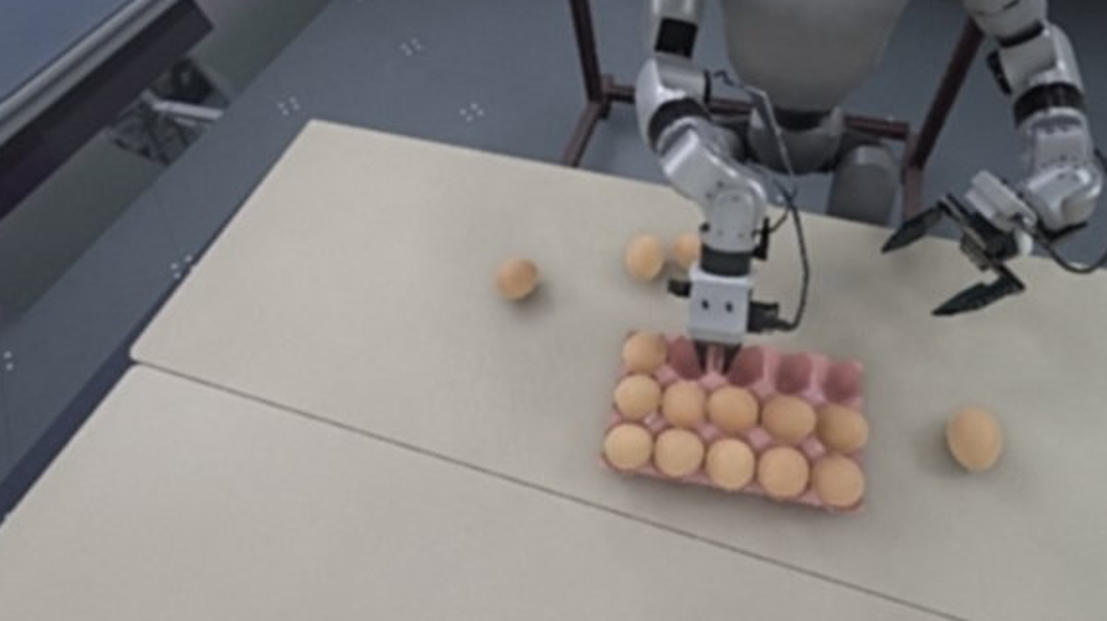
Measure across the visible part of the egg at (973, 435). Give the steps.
True size ≈ 5.2 cm
Endpoints: (973, 408), (973, 468)
Apparent size = 468 − 408 = 60 px
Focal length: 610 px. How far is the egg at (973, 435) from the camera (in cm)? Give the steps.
Distance from the camera = focal length × true size / apparent size = 610 × 5.2 / 60 = 52.9 cm
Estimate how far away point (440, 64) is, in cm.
220.7
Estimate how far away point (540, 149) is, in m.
1.919
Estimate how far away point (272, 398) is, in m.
0.666
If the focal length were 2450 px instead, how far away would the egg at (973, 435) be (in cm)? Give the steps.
Distance from the camera = focal length × true size / apparent size = 2450 × 5.2 / 60 = 212.3 cm
